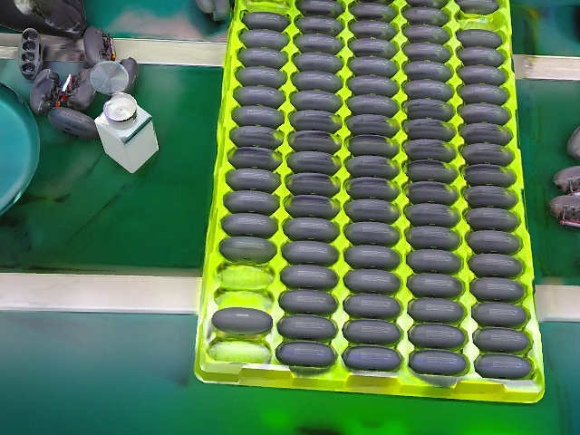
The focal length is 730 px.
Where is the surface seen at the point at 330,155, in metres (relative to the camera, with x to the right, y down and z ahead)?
(0.051, -0.079, 0.924)

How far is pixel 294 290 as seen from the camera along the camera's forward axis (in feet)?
2.792

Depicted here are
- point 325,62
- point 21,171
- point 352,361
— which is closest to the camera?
point 352,361

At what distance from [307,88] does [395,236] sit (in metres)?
0.239

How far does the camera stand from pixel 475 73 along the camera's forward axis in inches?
38.91

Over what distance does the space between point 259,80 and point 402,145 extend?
0.208 m

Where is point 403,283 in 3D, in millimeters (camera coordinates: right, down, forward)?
(136, 79, 867)

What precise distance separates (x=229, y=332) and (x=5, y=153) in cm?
36.7

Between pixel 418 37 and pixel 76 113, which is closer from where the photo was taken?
pixel 76 113

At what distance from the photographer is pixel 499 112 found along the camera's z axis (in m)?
0.965

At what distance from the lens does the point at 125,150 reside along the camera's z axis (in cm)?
87.7

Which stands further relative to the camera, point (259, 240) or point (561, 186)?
point (561, 186)

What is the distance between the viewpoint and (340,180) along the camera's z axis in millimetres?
921

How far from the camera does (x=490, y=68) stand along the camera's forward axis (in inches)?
39.05

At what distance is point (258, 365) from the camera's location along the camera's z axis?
2.678 ft

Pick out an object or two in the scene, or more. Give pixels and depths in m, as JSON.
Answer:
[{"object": "white plastic bottle", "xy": [121, 133], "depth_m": 0.862}, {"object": "grey oval case", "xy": [358, 331], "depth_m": 0.832}]

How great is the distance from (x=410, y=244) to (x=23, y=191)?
48.5cm

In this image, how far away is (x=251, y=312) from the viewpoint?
0.816m
